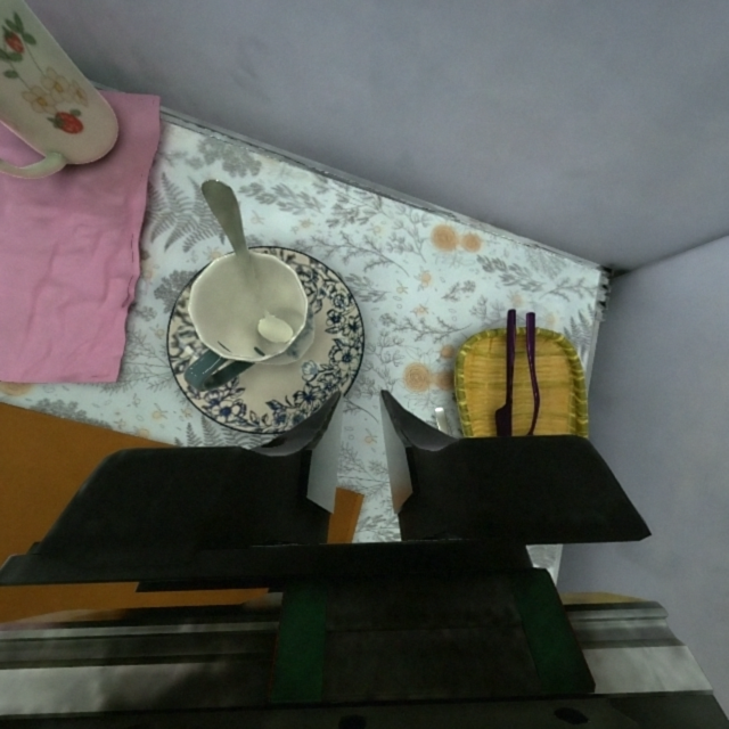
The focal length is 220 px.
depth reading for the dark purple knife at pixel (504, 427) (metres) = 0.28
depth reading for the dark purple fork at pixel (537, 395) (metres) = 0.27
depth reading for point (152, 237) (metres) = 0.27
depth reading for the silver spoon at pixel (224, 214) (metres) = 0.14
depth reading for point (358, 480) (metres) = 0.28
depth reading for point (62, 160) (metres) = 0.25
sensor-to-point (271, 169) distance (metres) = 0.29
camera range to point (125, 182) (metres) = 0.27
